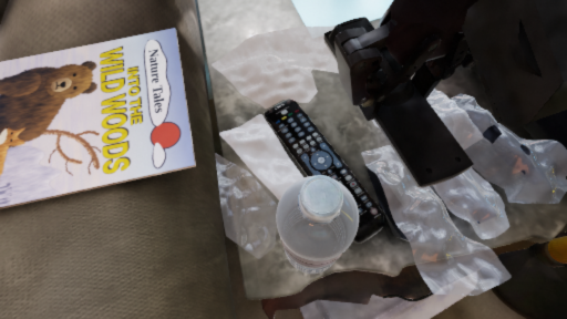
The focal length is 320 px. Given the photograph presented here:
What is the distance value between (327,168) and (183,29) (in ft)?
0.867

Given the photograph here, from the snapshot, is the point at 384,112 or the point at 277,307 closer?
the point at 384,112

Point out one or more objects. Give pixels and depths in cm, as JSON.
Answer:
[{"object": "translucent sheet", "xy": [257, 75], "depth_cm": 45.8}, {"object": "dark flat bar", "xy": [436, 150], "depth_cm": 26.2}, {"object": "clear plastic bag", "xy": [466, 196], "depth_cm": 33.7}, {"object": "white wrapper", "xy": [250, 143], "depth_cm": 39.6}, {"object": "clear plastic water bottle", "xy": [308, 242], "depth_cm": 21.0}, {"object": "translucent bag", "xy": [526, 178], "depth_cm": 34.4}]

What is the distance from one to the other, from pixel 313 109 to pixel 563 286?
866 millimetres

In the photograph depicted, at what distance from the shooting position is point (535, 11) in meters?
0.098

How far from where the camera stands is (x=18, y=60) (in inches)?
11.94

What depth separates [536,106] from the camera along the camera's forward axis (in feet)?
0.338

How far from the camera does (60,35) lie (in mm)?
317

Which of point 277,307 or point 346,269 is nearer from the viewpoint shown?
point 346,269

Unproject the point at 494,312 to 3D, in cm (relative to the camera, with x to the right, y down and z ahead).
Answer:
(56.1, 40.8, 83.9)

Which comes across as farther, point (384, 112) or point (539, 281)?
point (539, 281)

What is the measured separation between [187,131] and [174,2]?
243 mm

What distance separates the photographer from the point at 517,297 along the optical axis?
0.823 m

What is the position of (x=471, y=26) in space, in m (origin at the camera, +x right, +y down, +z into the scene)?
(0.068, -0.048, 0.114)

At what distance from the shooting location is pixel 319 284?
0.547 metres

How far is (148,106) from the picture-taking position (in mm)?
282

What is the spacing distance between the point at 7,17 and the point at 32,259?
286 millimetres

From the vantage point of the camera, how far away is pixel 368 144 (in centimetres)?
42.3
